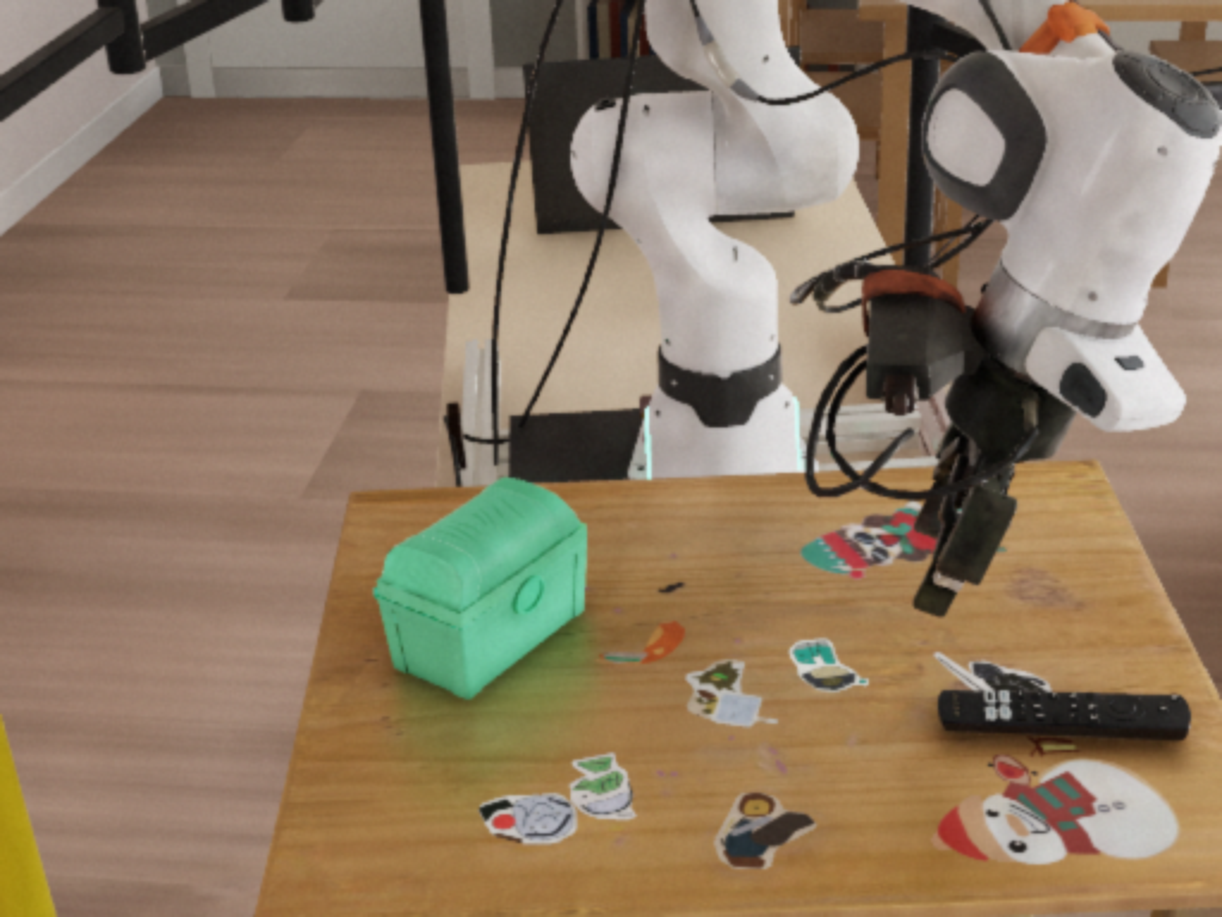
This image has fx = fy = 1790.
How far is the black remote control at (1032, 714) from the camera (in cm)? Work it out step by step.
Real size ≈ 15.6 cm
Opposite edges: (938, 713), (1190, 717)
Size in the image = √((1190 - 938)² + (717 - 713)²) = 252 px
Depth = focal length · real size / size in the image = 1790 · 15.6 / 252 = 110.8 cm
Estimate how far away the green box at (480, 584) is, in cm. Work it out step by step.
Real size ≈ 15.8 cm
Opposite edges: (391, 654), (575, 511)
Size in the image = √((575 - 391)² + (654 - 511)²) = 233 px
Depth = focal length · real size / size in the image = 1790 · 15.8 / 233 = 121.4 cm
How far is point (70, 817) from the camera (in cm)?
254.9
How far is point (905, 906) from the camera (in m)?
1.009
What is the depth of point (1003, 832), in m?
1.059
